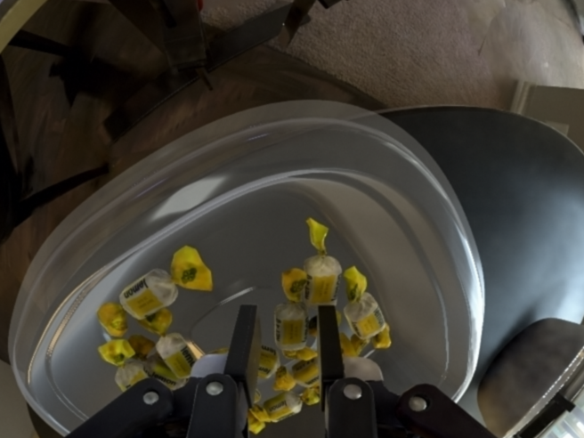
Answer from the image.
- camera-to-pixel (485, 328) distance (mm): 174
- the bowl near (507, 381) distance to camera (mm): 158
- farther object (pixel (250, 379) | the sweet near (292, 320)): sweet near (292, 320)
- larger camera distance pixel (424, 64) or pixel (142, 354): pixel (424, 64)
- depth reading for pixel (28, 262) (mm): 738
